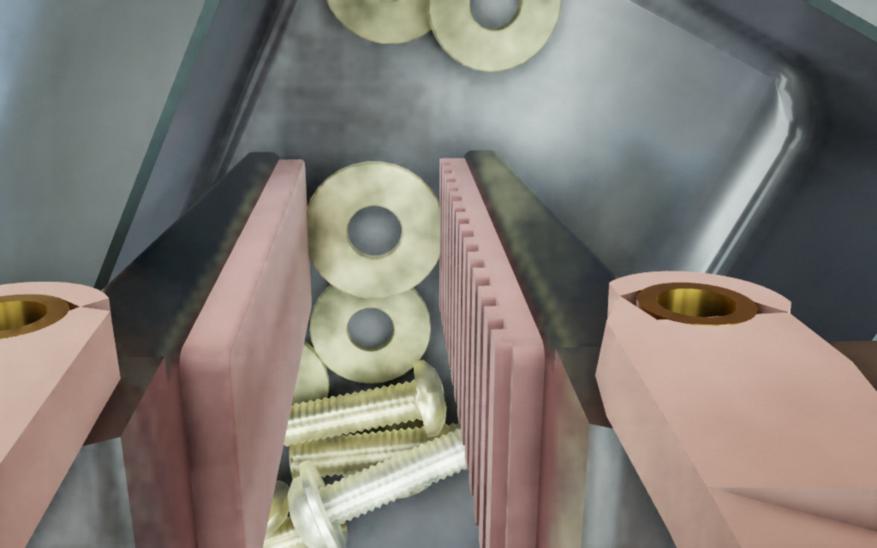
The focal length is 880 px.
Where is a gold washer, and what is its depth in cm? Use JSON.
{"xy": [337, 256], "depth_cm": 10.9}
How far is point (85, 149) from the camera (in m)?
0.084
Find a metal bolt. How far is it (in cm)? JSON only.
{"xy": [322, 520], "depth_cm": 11.6}
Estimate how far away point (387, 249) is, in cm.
12.5
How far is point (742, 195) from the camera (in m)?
0.125
